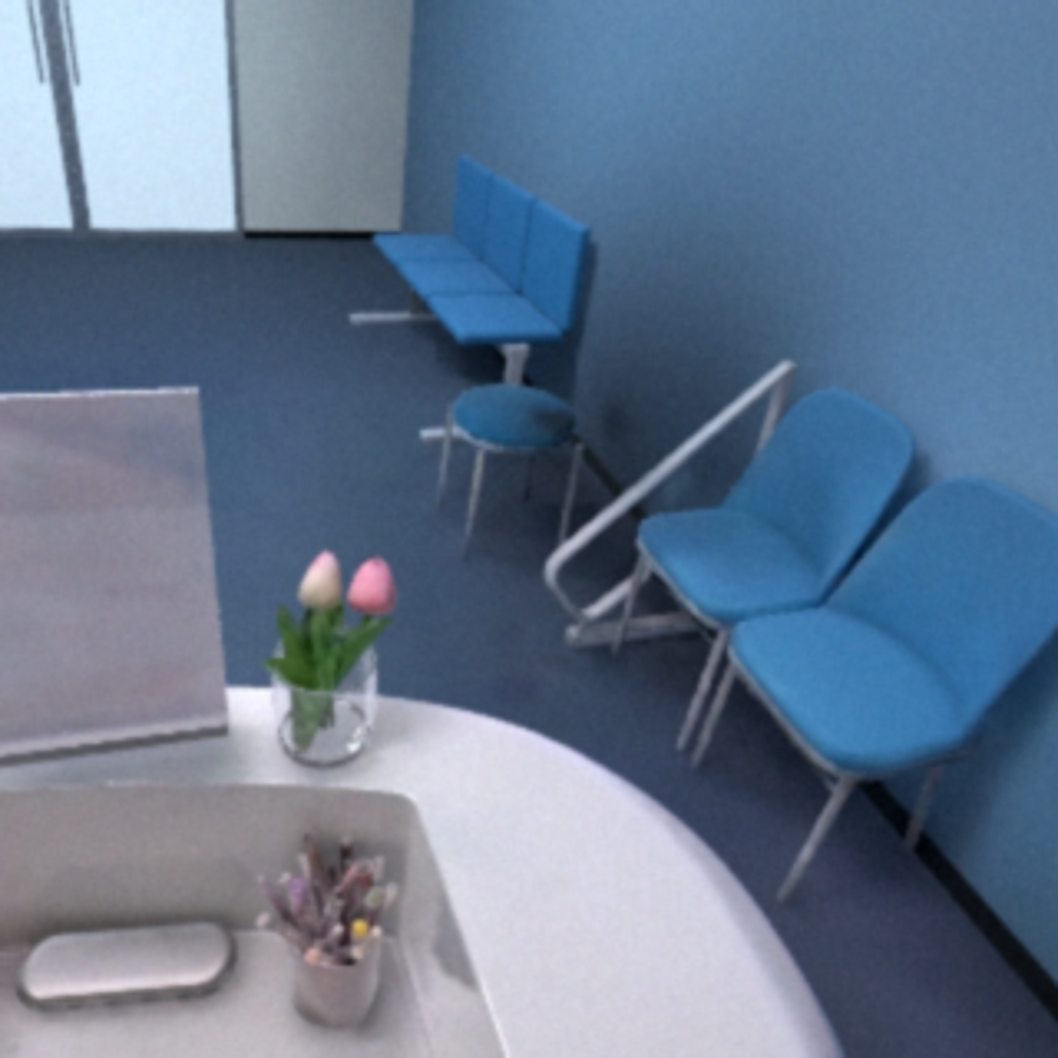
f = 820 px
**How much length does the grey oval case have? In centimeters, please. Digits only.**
17.5

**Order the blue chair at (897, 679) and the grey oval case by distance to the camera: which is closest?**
grey oval case

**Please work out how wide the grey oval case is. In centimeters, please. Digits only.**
6.2

